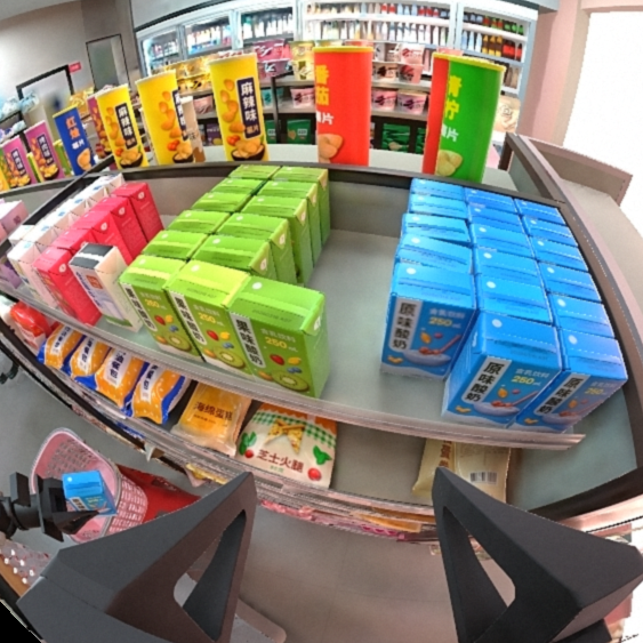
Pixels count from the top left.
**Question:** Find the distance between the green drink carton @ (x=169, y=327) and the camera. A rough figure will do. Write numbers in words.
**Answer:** Twenty-eight centimetres.

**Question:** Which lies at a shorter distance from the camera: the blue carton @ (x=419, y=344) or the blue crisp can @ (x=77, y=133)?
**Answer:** The blue carton.

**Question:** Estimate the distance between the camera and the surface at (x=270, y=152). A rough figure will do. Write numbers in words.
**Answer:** Sixty-three centimetres.

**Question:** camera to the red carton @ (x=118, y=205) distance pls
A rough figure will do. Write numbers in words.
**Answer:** Thirty-six centimetres.

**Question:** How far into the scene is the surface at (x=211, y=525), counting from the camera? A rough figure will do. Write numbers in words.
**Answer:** Seven centimetres.

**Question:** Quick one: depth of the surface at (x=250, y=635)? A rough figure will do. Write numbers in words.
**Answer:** Seventy-four centimetres.

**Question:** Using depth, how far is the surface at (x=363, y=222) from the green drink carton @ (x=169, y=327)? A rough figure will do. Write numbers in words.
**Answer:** Thirty centimetres.

